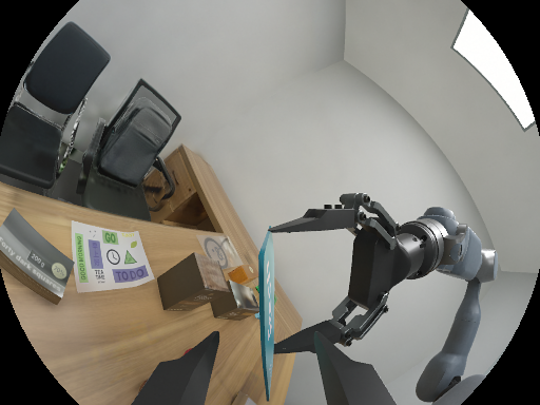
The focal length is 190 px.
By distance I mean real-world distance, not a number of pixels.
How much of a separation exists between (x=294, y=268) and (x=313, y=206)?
480 millimetres

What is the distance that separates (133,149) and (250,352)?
1051 mm

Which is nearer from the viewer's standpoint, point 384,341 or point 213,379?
point 213,379

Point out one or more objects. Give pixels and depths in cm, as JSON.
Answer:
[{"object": "office chair", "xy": [118, 204], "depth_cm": 76.3}, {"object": "backpack", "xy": [143, 121], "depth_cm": 75.7}, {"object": "visitor chair", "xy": [101, 66], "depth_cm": 51.2}, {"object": "white printed paper sheet", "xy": [110, 269], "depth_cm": 27.9}, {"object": "upright box", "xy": [182, 280], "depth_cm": 36.6}, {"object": "teal sachet", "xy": [267, 375], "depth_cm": 5.5}]

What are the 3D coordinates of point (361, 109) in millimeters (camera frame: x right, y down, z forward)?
(833, -852, 1468)

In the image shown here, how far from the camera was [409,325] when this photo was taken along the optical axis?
1.008 metres

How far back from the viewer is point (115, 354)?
0.170 meters

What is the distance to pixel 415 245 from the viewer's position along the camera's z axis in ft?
0.502

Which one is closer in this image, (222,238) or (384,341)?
(222,238)

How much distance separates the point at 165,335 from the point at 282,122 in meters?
1.679

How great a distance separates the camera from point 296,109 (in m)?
1.606

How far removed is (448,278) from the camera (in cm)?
99.7

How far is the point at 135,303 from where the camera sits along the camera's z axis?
291mm

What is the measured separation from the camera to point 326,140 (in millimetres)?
1480

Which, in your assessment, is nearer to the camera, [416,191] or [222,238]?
[222,238]

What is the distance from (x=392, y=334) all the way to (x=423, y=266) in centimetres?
152.7

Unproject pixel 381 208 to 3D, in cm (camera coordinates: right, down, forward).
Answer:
(8.1, 0.4, 12.3)

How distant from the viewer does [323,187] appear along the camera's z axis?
55.48 inches
